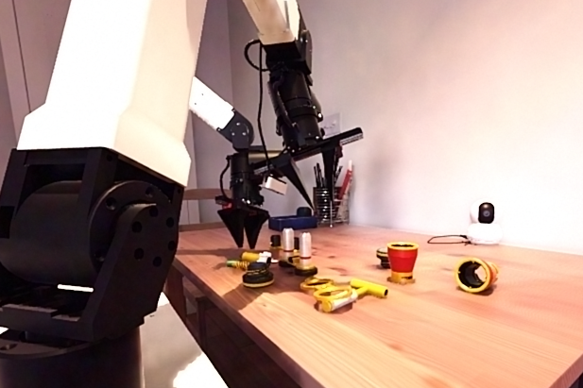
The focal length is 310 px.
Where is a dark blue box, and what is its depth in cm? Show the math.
Pixel: (277, 223)
Edges: (268, 224), (317, 221)
Span in pixels = √((317 - 268)² + (224 - 221)²) = 49 px
Actual span ≈ 19.1 cm
Depth = focal length · actual span / span in pixels = 310 · 19.1 / 49 = 120.8 cm
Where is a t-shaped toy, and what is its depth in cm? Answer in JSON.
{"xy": [376, 291], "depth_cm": 44.9}
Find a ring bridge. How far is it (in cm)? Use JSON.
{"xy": [322, 289], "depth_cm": 44.1}
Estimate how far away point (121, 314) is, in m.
0.145
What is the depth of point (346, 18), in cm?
124.9
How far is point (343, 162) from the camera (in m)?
1.354
